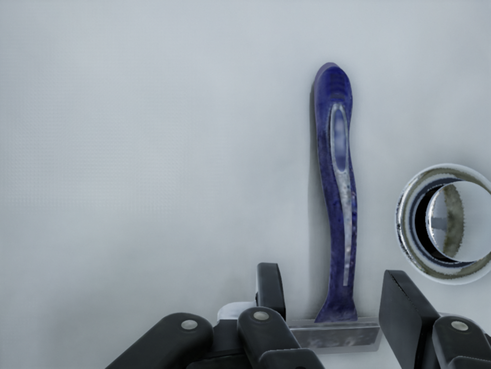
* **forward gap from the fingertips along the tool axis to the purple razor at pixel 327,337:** 1.8cm.
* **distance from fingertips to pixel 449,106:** 11.4cm.
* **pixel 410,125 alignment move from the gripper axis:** Right: 4.8cm, up: 5.1cm.
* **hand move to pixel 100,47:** Left: 8.8cm, up: 8.5cm, forward: 4.1cm.
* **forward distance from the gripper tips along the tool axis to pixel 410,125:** 6.6cm.
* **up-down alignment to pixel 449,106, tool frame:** Up: 5.9cm.
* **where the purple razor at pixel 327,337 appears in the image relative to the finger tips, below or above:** Below.
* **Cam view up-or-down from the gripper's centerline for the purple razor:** Down.
